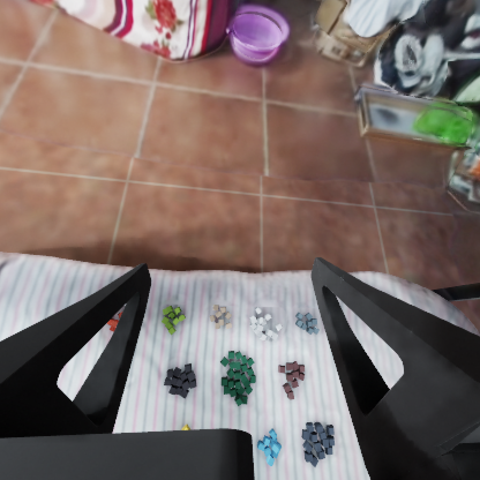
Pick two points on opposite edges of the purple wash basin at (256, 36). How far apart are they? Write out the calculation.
Real size ≈ 28.5 cm
Edges: (232, 25), (275, 47)
Size in the image = √((275 − 232)² + (47 − 25)²) = 48 px
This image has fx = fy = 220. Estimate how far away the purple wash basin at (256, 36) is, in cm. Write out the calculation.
Distance = focal length × real size / size in the image = 220 × 28.5 / 48 = 130.6 cm
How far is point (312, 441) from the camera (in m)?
0.35
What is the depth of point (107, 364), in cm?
8.9
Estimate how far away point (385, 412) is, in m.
0.07
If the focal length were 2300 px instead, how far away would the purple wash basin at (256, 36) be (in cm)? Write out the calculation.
Distance = focal length × real size / size in the image = 2300 × 28.5 / 48 = 1365.6 cm
